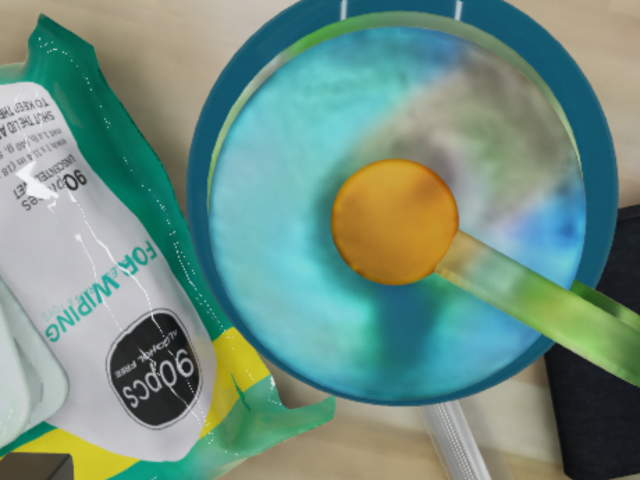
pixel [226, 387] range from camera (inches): 16
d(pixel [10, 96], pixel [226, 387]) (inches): 4
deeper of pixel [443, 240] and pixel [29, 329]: pixel [29, 329]
